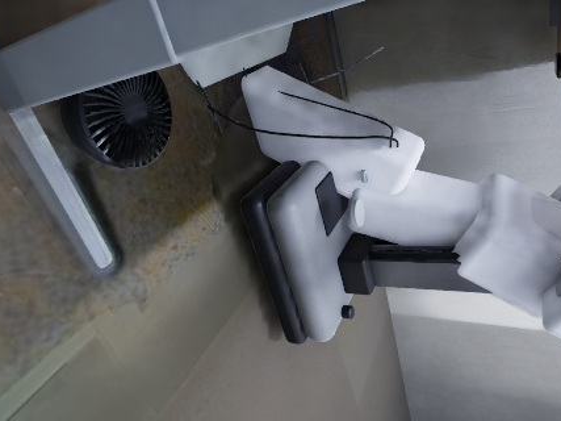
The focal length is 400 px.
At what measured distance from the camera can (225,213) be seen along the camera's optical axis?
1.06 metres

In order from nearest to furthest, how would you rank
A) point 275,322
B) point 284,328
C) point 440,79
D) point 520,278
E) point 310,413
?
point 520,278
point 284,328
point 275,322
point 310,413
point 440,79

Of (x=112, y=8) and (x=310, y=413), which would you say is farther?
(x=310, y=413)

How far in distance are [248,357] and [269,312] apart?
15.4cm

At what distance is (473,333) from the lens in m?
2.18

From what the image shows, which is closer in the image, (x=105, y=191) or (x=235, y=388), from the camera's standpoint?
(x=105, y=191)

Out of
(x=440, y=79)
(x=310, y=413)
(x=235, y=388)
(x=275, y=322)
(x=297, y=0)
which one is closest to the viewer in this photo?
(x=297, y=0)

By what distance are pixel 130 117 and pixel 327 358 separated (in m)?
1.25

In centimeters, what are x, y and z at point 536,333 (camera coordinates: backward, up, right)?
(-200.7, -62.0, 129.4)

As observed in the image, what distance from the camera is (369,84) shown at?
1811 mm

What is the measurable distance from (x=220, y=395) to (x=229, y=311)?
0.21 m

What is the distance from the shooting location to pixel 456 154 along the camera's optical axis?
1780mm

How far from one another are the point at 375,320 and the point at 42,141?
1.85 meters

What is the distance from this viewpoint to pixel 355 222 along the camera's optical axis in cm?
100.9

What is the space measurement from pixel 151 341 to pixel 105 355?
0.355ft

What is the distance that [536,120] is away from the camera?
1.58 m

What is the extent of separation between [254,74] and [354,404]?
4.903ft

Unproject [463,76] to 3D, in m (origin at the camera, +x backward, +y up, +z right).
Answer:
(-1.626, 0.545, 0.747)

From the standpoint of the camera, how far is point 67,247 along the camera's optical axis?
0.68m

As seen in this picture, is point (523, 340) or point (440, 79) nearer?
point (440, 79)

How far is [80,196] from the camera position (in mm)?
708

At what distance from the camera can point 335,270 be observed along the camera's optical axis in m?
1.16

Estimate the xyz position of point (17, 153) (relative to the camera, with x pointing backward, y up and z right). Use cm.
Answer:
(-62.0, 8.9, -40.7)
